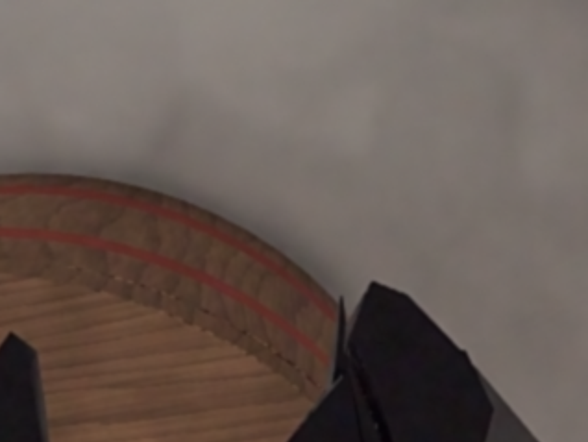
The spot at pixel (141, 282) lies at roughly 18.5 cm from the camera.
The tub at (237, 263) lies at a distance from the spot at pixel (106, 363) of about 3.7 cm.
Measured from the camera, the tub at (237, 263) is 20.8 cm away.
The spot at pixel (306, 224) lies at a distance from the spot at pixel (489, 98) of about 4.7 cm.
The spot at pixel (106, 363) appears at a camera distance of 18.4 cm.
